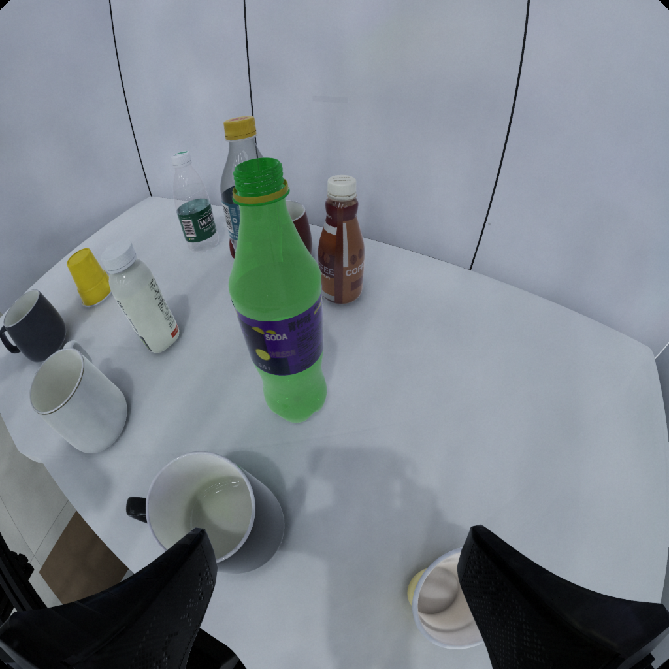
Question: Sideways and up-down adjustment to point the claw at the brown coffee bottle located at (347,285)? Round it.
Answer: right: 1 centimeter / up: 10 centimeters

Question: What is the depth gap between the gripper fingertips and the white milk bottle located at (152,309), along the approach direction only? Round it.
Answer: 25 centimeters

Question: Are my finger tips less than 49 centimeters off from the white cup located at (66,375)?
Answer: yes

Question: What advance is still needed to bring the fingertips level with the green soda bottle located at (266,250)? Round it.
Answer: 10 centimeters

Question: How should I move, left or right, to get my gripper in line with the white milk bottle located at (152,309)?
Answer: left

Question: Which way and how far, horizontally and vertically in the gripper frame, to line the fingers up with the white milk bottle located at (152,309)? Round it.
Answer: left: 21 centimeters, up: 8 centimeters

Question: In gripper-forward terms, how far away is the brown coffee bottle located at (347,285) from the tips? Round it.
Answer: 32 centimeters

